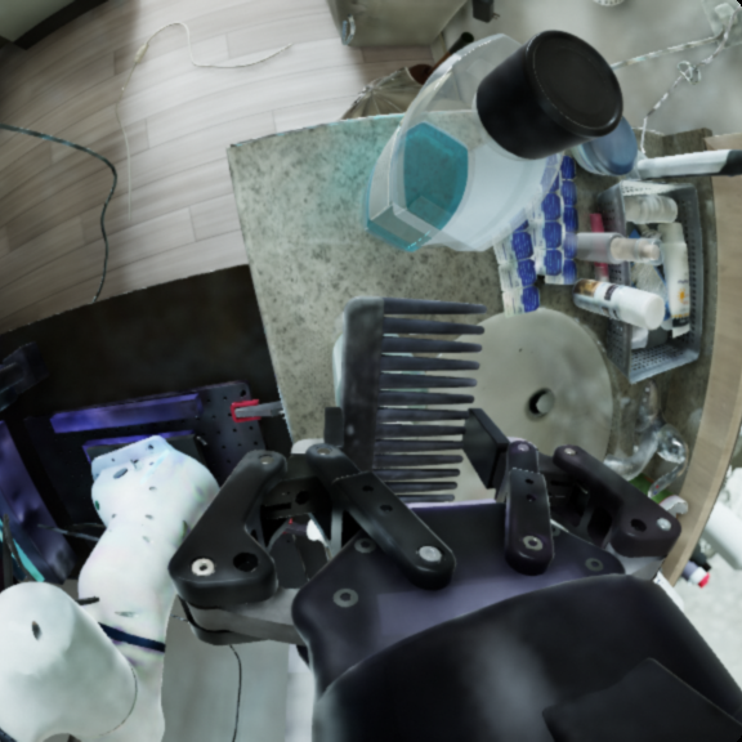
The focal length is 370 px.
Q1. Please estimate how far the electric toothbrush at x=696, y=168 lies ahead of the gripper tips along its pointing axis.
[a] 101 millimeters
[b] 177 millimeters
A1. a

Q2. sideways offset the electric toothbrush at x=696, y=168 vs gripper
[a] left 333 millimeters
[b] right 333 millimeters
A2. b

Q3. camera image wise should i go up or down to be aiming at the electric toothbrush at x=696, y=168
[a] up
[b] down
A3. a

